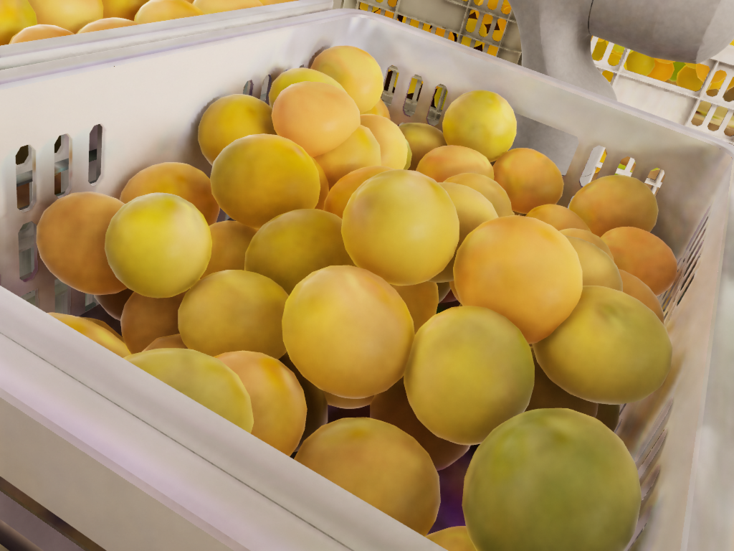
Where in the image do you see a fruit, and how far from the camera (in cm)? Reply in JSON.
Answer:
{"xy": [335, 334], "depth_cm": 28.5}

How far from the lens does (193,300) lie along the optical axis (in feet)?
1.063

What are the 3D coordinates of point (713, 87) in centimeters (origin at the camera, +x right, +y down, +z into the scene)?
(55.8, -30.2, 114.0)

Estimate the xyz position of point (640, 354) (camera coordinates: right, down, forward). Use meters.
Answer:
(0.118, 0.034, 0.306)

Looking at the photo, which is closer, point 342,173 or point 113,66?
point 113,66

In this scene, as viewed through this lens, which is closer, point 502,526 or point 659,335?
point 502,526

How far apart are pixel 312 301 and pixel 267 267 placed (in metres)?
0.070

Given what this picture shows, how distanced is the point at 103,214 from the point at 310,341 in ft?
0.466

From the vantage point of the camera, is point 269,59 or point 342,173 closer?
point 342,173

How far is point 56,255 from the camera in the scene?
1.155 feet

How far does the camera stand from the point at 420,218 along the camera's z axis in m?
0.305

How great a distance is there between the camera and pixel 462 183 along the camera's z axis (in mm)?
493

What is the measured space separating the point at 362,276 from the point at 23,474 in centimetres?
15.5

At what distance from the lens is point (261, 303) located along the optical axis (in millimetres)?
326

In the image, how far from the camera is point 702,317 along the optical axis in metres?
0.322

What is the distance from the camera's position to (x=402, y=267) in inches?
12.26

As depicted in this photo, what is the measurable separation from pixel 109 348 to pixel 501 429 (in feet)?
0.496

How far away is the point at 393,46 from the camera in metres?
0.612
